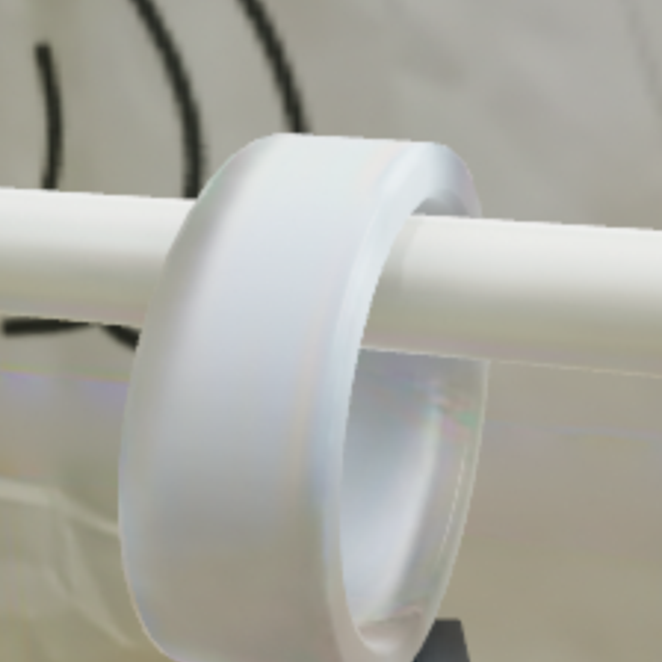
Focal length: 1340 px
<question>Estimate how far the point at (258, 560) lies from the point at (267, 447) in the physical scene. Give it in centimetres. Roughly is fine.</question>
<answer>1 centimetre</answer>
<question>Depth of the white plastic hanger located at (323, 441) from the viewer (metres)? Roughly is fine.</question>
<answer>0.11 metres</answer>
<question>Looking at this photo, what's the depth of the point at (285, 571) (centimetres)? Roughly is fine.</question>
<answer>11 centimetres</answer>
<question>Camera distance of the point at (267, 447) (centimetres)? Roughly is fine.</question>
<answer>11 centimetres</answer>
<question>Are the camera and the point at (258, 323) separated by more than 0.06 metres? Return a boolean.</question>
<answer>true</answer>
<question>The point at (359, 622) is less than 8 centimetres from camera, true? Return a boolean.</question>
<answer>false</answer>
